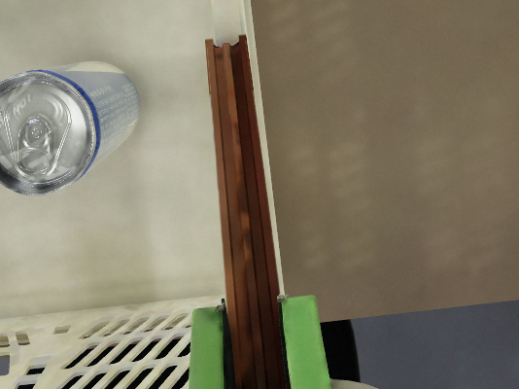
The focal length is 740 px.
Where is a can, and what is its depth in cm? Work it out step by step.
Location: (21, 134)
Endpoints: (31, 70), (83, 174)
Span in pixels = √((83 - 31)² + (174 - 70)²) = 116 px
Physical span ≈ 4.7 cm
Depth = focal length × physical span / span in pixels = 740 × 4.7 / 116 = 30.0 cm
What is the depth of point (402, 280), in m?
0.458
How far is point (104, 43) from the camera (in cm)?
43.1
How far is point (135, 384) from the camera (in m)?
0.918
